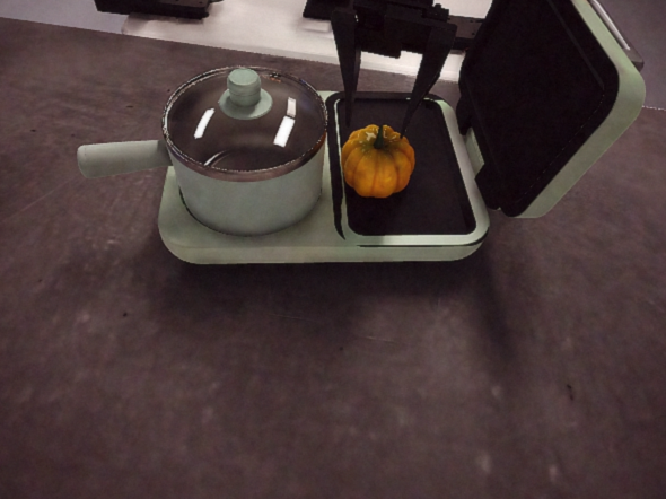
[request] Looking at this photo, what's the depth of the small green pot seen at (281,195)?
[reply] Around 17.6 inches.
[request] Looking at this photo, what's the depth of the yellow pumpkin seen at (385,164)?
[reply] Around 19.4 inches.
[request] Looking at this photo, what's the depth of the spot at (430,245)?
[reply] Around 19.3 inches.
[request] Looking at this photo, what's the depth of the clear lid seen at (247,106)?
[reply] Around 16.9 inches.
[request] Looking at this photo, what's the depth of the spot at (402,420)?
[reply] Around 17.3 inches.
